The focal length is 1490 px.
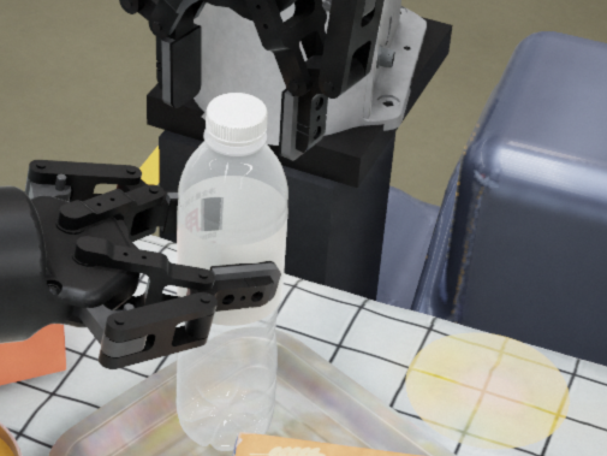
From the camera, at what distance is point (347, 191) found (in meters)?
1.11

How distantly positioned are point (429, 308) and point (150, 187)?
0.45 metres

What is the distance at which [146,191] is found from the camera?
30.35 inches

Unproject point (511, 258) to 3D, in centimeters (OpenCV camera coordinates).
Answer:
(15.3, 2.2, 110.1)

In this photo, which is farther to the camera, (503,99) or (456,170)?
(456,170)

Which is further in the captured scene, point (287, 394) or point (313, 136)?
point (287, 394)

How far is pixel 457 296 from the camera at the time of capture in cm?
114.5

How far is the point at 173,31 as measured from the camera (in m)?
0.70

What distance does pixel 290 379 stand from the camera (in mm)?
908

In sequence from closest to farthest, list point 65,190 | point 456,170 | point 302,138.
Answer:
point 302,138 < point 65,190 < point 456,170

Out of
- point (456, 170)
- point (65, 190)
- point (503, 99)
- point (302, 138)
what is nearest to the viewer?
point (302, 138)

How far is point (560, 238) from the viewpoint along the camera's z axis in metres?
1.07

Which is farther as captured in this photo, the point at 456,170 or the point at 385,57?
the point at 456,170

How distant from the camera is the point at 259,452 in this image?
78.1cm

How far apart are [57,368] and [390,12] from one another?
391mm

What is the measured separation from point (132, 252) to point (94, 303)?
0.04 metres

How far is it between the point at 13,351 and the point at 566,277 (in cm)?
42.1

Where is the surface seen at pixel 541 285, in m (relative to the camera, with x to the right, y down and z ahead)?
(0.175, 0.043, 1.106)

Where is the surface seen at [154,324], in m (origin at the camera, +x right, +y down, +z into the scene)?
(-0.069, 0.044, 0.688)

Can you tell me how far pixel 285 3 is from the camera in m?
0.65

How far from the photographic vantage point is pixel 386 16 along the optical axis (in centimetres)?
110.4

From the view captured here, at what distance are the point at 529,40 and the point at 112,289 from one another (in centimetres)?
58.3
